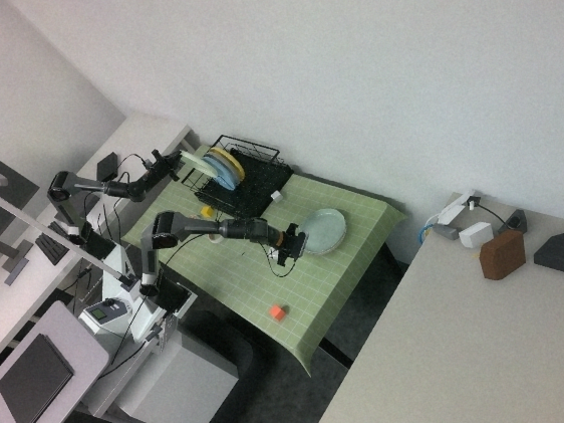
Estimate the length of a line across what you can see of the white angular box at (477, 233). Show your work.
Physical span ≈ 8.9 cm
Edge pixels: (461, 242), (491, 227)
Span in the image = √((491 - 461)² + (242 - 227)²) = 34 px
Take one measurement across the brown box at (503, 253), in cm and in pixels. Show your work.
Physical span ≈ 11.5 cm
Edge pixels: (481, 268), (523, 242)
Span in the image = √((523 - 481)² + (268 - 242)²) = 49 px
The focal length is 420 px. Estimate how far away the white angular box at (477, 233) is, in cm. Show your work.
Distance from the camera = focal length × physical span / span in the image = 420 × 8.9 / 34 = 109.9 cm
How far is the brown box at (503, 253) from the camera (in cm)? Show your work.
Distance from the camera = focal length × physical span / span in the image = 420 × 11.5 / 49 = 98.6 cm
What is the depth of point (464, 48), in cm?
82.6
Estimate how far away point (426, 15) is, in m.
0.811
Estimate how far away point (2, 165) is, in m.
2.062
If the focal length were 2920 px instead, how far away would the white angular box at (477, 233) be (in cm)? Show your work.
Distance from the camera = focal length × physical span / span in the image = 2920 × 8.9 / 34 = 764.4 cm
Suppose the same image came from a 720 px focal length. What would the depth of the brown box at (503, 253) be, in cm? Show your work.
Distance from the camera = focal length × physical span / span in the image = 720 × 11.5 / 49 = 169.0 cm
